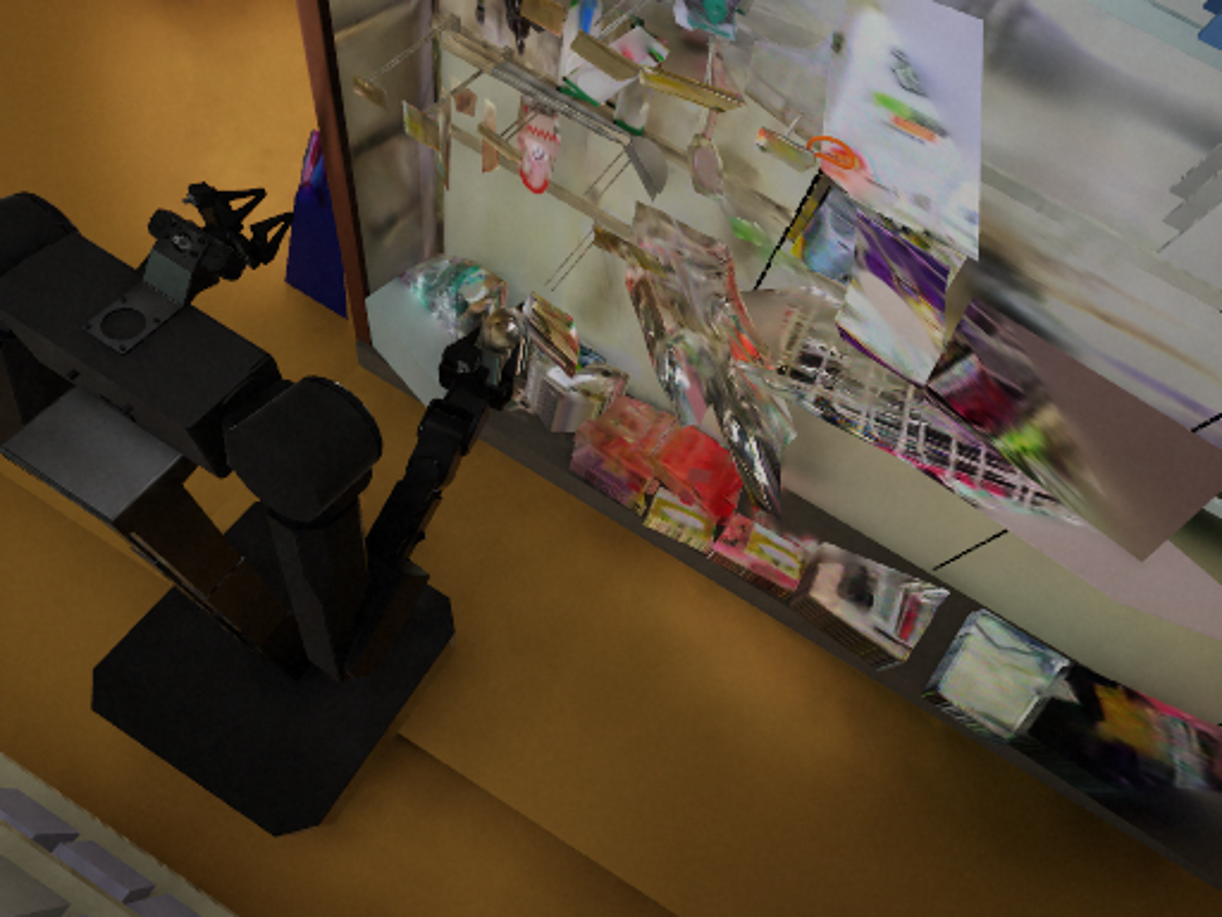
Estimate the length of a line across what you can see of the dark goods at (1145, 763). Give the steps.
True size ≈ 36.0 cm
Edge pixels: (1114, 812), (1181, 710)
Apparent size = √((1181 - 1114)² + (812 - 710)²) = 122 px
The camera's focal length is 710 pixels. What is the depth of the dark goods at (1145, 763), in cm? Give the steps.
Distance from the camera = focal length × true size / apparent size = 710 × 36.0 / 122 = 209.5 cm
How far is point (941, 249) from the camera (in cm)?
119.7
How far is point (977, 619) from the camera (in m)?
2.090
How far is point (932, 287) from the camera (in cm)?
117.3
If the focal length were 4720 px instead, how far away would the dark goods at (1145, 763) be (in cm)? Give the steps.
Distance from the camera = focal length × true size / apparent size = 4720 × 36.0 / 122 = 1392.8 cm
